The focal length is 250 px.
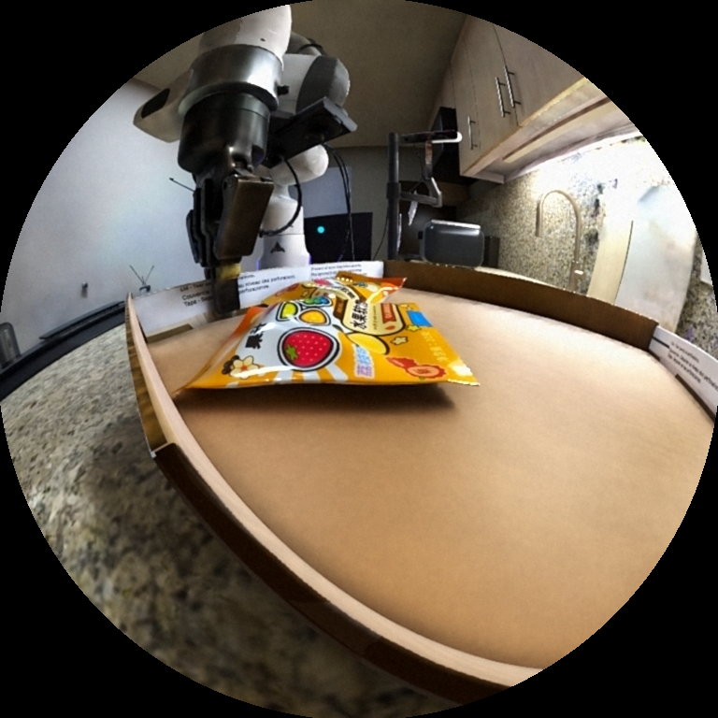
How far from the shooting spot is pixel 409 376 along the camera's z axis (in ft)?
0.269

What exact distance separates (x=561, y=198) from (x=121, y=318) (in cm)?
207.7

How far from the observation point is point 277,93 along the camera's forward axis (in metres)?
0.111

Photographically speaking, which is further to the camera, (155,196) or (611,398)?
(155,196)

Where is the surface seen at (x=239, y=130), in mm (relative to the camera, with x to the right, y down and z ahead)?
(-83, -158, 106)

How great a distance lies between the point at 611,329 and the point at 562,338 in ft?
0.401

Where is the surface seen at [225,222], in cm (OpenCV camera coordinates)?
(-8.2, -8.4, 12.2)

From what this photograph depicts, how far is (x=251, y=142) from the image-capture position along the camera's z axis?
11.8 centimetres

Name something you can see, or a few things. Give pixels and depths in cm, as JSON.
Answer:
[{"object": "kitchen appliance", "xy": [462, 250], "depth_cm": 97.3}, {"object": "rectangular panel", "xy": [631, 284], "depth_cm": 36.1}, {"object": "cabinet door", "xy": [496, 122], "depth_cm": 56.3}]

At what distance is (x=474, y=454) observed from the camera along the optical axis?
61mm

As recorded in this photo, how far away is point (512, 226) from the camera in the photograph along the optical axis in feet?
3.682

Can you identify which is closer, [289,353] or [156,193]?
[289,353]

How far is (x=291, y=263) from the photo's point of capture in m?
0.566

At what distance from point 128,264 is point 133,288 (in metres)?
0.167

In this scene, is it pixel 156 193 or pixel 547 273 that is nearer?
pixel 547 273

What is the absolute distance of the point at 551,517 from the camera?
3.8 centimetres

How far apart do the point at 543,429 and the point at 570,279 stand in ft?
3.140

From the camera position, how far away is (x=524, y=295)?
0.806 feet
